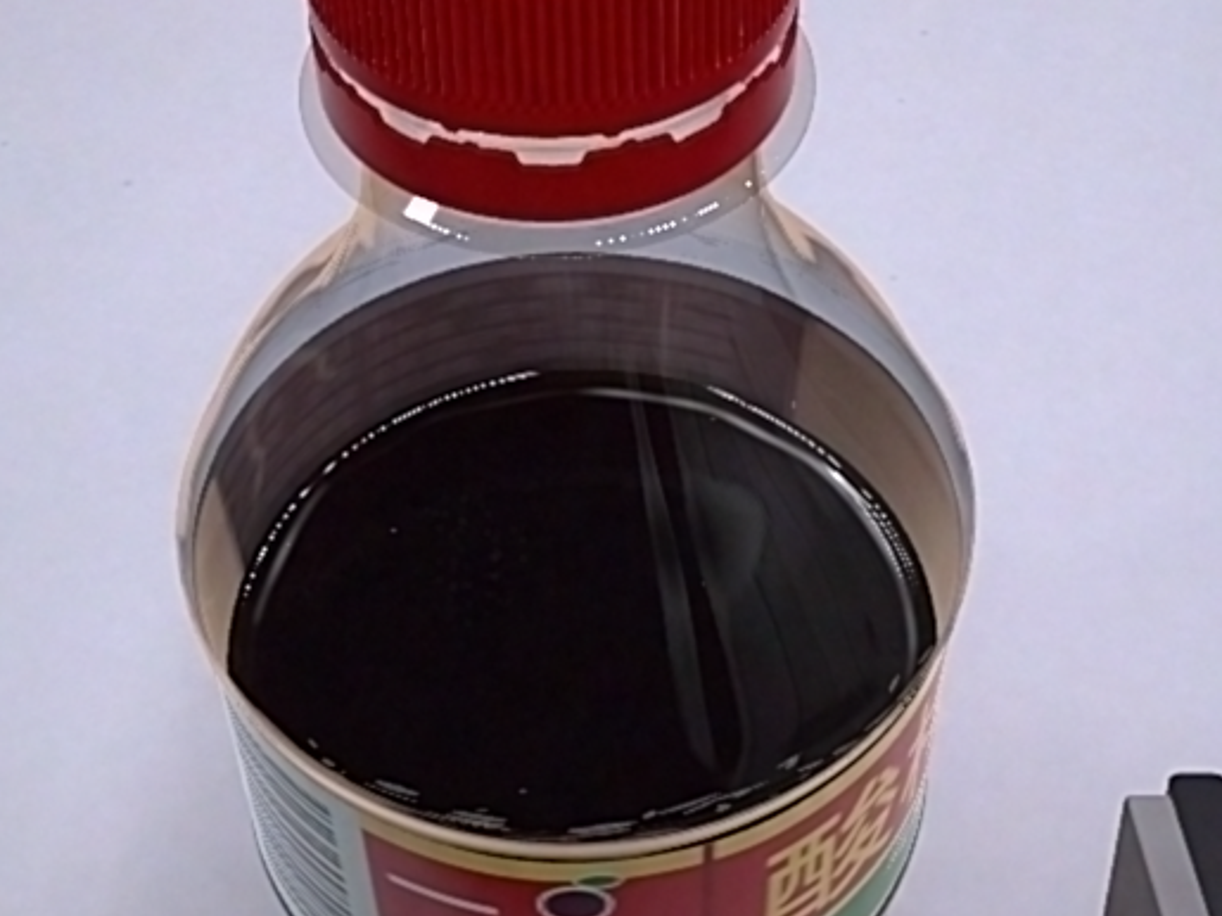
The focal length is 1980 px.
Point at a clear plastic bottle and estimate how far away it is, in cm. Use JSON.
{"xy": [601, 905], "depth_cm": 14.3}
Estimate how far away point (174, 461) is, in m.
0.292
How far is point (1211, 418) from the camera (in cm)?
29.5
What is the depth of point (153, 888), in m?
0.245
